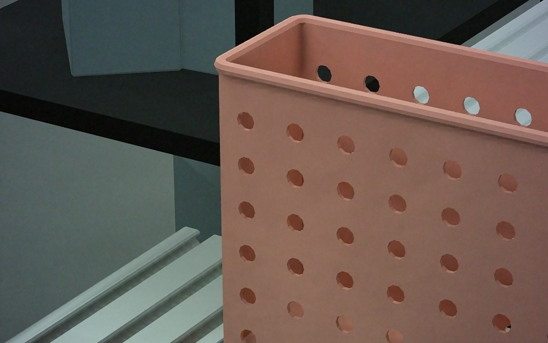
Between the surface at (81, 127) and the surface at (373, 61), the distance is 90 cm.
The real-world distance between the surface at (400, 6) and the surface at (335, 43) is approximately 111 cm.
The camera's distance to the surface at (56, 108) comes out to 184 cm.
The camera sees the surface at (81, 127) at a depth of 183 cm.
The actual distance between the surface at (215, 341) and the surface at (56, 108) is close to 87 cm.
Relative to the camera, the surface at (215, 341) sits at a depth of 100 cm.
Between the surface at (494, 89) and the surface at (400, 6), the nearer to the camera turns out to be the surface at (494, 89).
